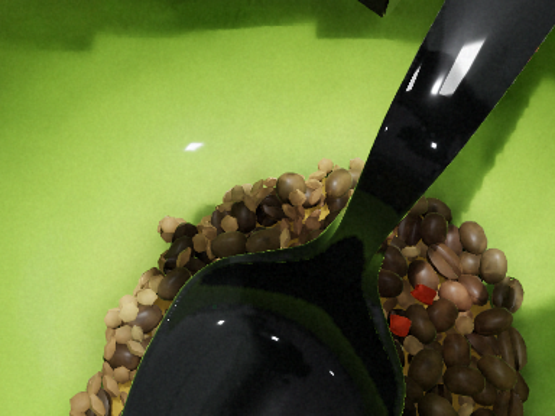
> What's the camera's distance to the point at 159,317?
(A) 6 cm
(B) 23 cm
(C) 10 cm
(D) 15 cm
(D) 15 cm
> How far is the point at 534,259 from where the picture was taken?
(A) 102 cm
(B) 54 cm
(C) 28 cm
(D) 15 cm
(D) 15 cm
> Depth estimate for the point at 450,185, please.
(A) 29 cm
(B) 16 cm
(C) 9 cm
(B) 16 cm
